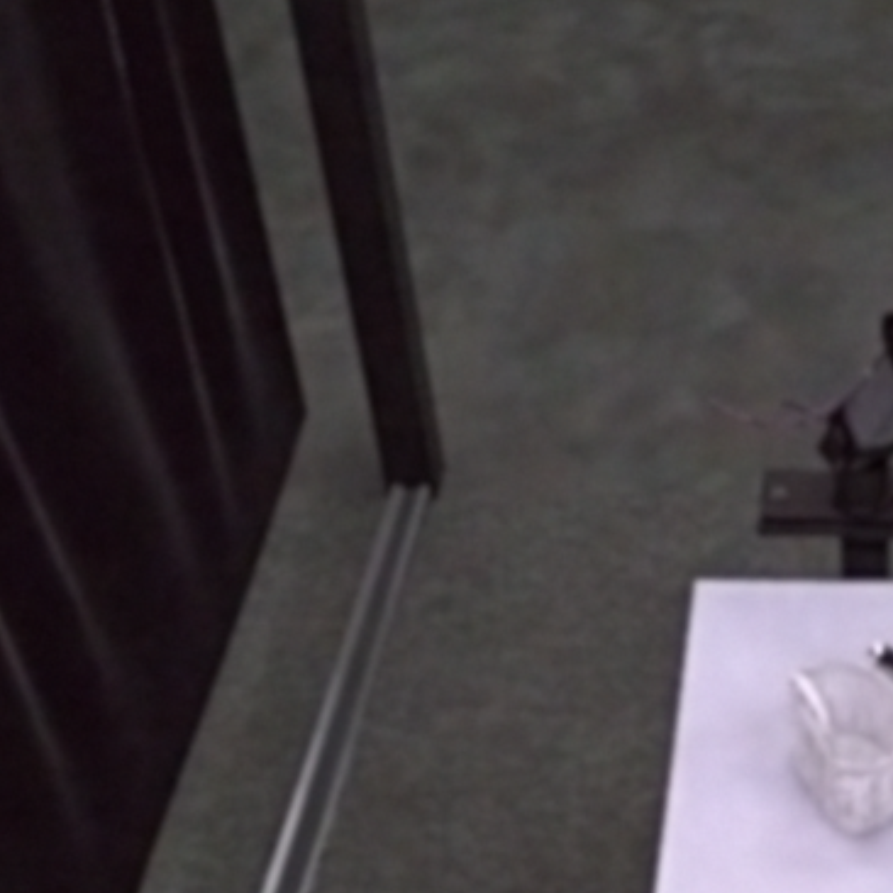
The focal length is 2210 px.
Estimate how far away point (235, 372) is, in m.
3.03
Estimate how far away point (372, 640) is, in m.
3.10
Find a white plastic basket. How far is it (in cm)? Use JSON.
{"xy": [821, 774], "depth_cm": 201.0}
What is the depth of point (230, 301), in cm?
300.0
